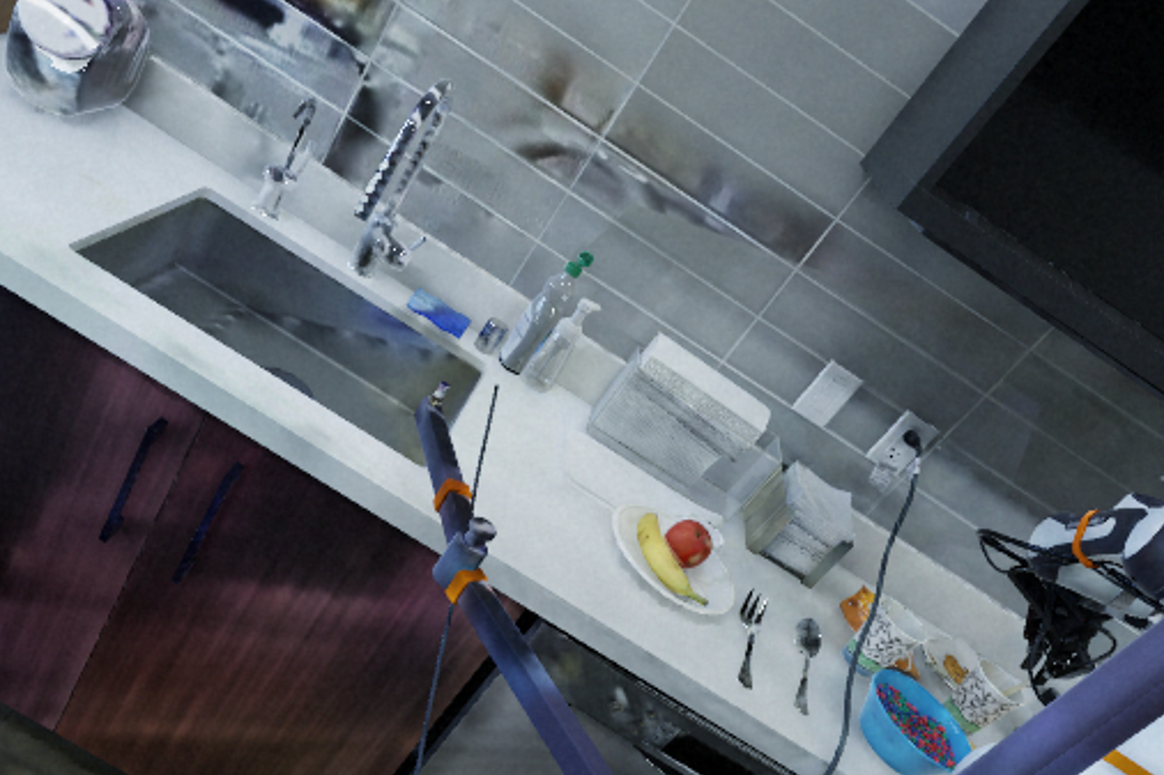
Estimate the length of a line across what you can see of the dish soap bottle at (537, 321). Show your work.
True size ≈ 24.9 cm
Edges: (506, 369), (585, 250)
Size in pixels = sqrt((585 - 506)^2 + (369 - 250)^2) = 143 px
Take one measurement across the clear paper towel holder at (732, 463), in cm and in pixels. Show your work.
True size ≈ 31.4 cm
Edges: (609, 386), (760, 485)
Size in pixels = sqrt((760 - 609)^2 + (485 - 386)^2) = 181 px
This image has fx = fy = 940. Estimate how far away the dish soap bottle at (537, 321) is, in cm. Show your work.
Depth = focal length * true size / size in pixels = 940 * 24.9 / 143 = 163.7 cm
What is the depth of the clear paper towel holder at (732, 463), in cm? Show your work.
Depth = focal length * true size / size in pixels = 940 * 31.4 / 181 = 163.1 cm
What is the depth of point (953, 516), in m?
1.736
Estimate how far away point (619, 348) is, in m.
1.715
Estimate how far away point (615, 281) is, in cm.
166.2
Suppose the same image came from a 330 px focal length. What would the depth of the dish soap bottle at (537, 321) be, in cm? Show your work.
Depth = focal length * true size / size in pixels = 330 * 24.9 / 143 = 57.5 cm
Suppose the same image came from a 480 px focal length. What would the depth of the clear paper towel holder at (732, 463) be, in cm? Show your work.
Depth = focal length * true size / size in pixels = 480 * 31.4 / 181 = 83.3 cm
